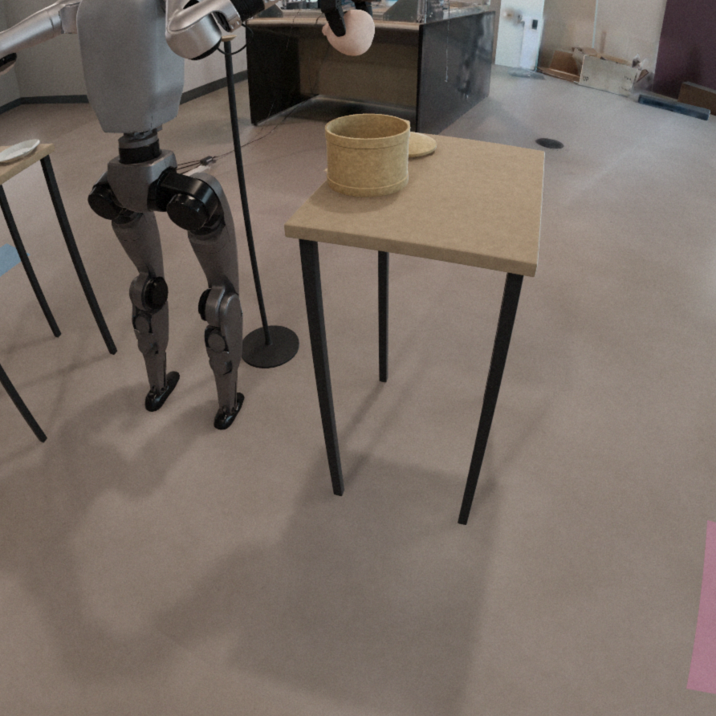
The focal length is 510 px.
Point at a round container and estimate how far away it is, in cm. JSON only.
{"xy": [359, 148], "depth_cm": 69.9}
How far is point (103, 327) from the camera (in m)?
1.38
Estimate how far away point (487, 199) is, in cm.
76.8
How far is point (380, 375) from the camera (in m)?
1.43
